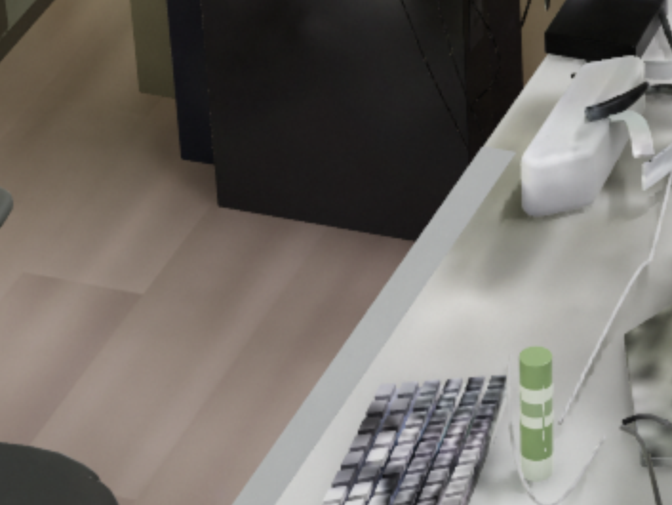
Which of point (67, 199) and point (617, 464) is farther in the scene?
point (67, 199)

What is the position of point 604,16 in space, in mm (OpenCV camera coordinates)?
(273, -240, 4037)

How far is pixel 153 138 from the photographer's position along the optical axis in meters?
5.298

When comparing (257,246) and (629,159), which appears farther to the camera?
(257,246)

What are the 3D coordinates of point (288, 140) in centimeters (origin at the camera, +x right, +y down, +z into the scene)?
(-6.0, -14.3, 504.6)

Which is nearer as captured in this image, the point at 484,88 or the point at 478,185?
the point at 478,185

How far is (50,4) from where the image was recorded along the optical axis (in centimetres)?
555.0

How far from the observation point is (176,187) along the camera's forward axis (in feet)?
17.042

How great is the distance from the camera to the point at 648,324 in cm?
361.5

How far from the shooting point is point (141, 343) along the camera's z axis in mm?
4904

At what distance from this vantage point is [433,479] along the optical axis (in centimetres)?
342.1

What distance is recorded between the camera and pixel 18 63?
5.477 metres

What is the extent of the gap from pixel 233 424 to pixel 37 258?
455mm

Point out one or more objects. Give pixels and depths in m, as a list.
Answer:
- glue stick (530, 382): 3.384 m
- power brick (625, 31): 4.010 m

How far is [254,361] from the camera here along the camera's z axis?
191.38 inches

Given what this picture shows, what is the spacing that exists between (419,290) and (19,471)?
0.516 meters

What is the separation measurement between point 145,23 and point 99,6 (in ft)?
0.929

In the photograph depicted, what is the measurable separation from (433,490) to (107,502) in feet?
2.026
